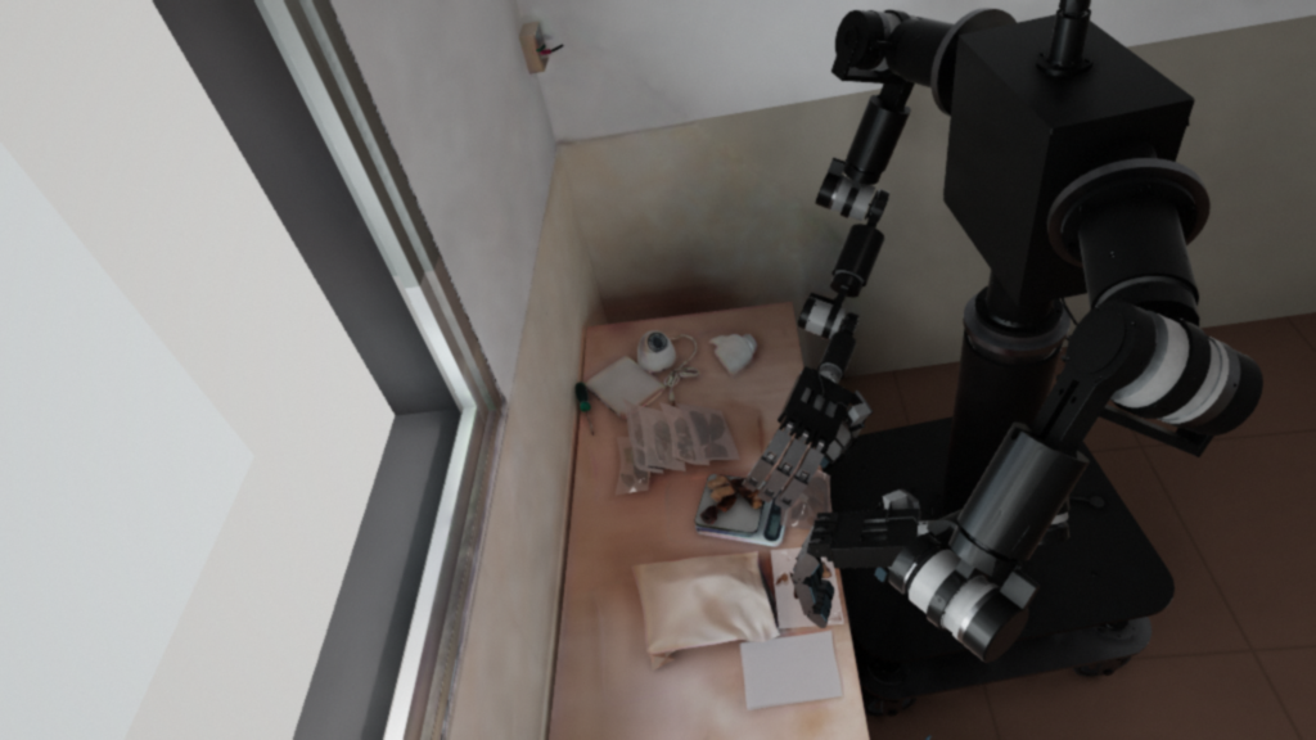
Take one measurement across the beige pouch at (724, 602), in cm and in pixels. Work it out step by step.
Physical size ≈ 23.6 cm
Edge pixels: (644, 617), (772, 594)
Size in the image = √((772 − 644)² + (617 − 594)²) = 130 px
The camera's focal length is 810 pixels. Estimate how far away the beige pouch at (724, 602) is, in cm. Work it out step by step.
Depth = focal length × physical size ÷ size in the image = 810 × 23.6 ÷ 130 = 147.0 cm
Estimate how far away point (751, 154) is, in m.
2.064
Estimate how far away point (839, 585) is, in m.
1.460
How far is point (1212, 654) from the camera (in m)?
1.848
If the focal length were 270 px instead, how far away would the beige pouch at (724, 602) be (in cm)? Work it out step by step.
Depth = focal length × physical size ÷ size in the image = 270 × 23.6 ÷ 130 = 49.0 cm
